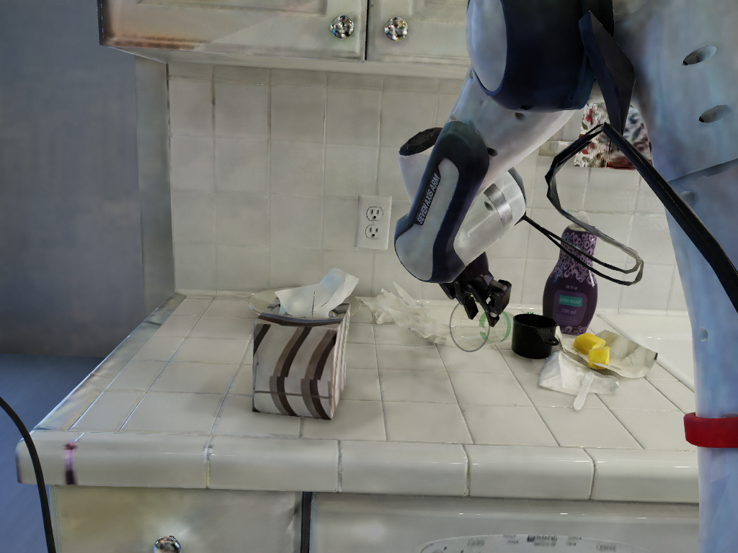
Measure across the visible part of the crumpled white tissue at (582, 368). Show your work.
Actual size ~ 12.0 cm
Opposite edges: (549, 356), (618, 381)
Apparent size = sqrt((618 - 549)**2 + (381 - 356)**2) = 73 px
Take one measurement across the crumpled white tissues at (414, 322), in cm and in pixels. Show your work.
Actual size ~ 11.2 cm
Opposite edges: (388, 311), (442, 334)
Apparent size = sqrt((442 - 388)**2 + (334 - 311)**2) = 59 px
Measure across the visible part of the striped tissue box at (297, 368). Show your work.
Actual size ~ 13.7 cm
Opposite edges: (294, 416), (301, 316)
Apparent size = sqrt((301 - 294)**2 + (416 - 316)**2) = 100 px
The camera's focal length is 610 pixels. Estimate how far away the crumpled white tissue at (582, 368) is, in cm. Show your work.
Distance from the camera = focal length * actual size / apparent size = 610 * 12.0 / 73 = 100.3 cm
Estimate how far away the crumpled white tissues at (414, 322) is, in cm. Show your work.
Distance from the camera = focal length * actual size / apparent size = 610 * 11.2 / 59 = 115.8 cm
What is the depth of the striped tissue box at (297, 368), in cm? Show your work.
Distance from the camera = focal length * actual size / apparent size = 610 * 13.7 / 100 = 83.6 cm
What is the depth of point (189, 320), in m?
1.157
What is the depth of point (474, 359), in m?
1.048
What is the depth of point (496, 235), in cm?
74.5
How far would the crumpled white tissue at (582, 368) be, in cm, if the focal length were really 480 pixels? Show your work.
Distance from the camera = focal length * actual size / apparent size = 480 * 12.0 / 73 = 78.9 cm
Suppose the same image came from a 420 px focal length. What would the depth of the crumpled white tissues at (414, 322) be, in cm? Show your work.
Distance from the camera = focal length * actual size / apparent size = 420 * 11.2 / 59 = 79.7 cm
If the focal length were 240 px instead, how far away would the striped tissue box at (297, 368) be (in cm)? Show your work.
Distance from the camera = focal length * actual size / apparent size = 240 * 13.7 / 100 = 32.9 cm
